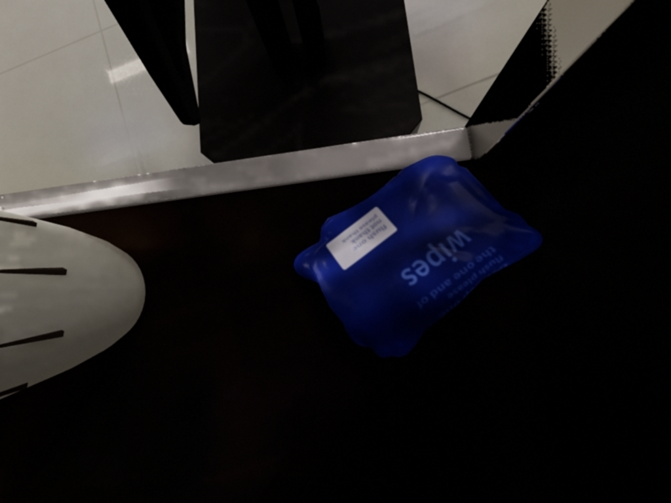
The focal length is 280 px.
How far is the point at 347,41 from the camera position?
2.500ft

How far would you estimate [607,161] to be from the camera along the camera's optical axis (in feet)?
0.30

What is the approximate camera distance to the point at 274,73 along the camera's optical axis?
0.77 m

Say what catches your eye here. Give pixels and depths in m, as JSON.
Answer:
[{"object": "blue wipes pack", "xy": [440, 254], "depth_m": 0.132}]

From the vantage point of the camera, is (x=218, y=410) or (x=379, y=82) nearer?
(x=218, y=410)

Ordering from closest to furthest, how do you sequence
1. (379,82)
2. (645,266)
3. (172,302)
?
(645,266) → (172,302) → (379,82)

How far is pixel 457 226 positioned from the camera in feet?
0.45

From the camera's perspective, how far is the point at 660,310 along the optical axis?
0.08m

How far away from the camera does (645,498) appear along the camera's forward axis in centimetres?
9.3

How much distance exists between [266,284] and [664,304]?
157 mm

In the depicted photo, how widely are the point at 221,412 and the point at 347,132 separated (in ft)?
2.33

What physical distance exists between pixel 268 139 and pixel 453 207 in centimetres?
71.5

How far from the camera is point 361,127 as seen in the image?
2.394 ft

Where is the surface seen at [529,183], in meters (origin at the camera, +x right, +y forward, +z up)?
(0.094, 0.134, 0.033)

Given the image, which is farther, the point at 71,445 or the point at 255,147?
the point at 255,147

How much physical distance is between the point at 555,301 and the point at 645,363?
4.0 centimetres

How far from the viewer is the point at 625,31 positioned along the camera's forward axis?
7.2cm

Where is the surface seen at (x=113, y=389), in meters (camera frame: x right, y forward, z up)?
(-0.130, 0.162, -0.081)
